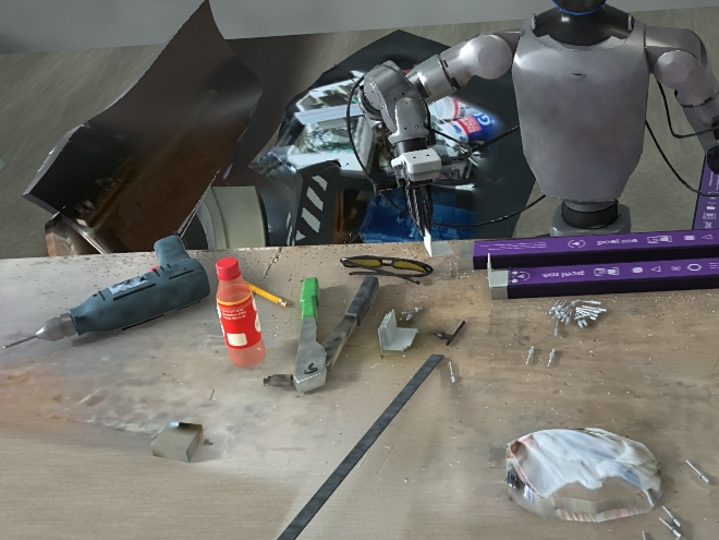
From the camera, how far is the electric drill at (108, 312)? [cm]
About 183 centimeters.
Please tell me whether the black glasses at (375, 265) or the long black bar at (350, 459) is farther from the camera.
The black glasses is farther.
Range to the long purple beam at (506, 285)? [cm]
The camera is 178 centimeters from the long purple beam at (506, 285).
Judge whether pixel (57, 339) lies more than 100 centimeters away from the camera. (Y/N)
Y
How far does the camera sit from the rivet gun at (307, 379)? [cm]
Roughly 165 centimeters from the viewpoint.
